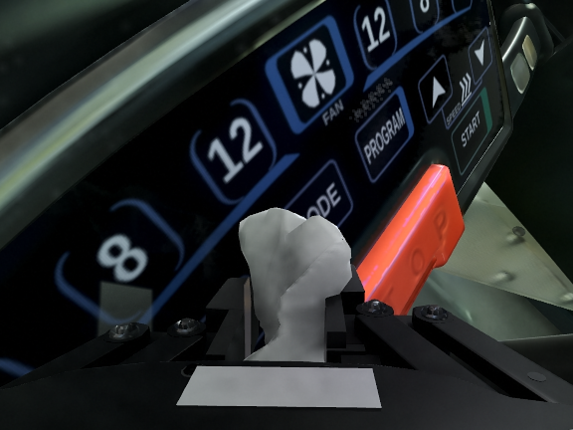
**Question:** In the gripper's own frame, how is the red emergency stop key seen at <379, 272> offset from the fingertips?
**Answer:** right: 1.2 in, down: 0.5 in, forward: 2.2 in

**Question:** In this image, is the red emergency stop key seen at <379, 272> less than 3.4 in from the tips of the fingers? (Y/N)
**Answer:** Y

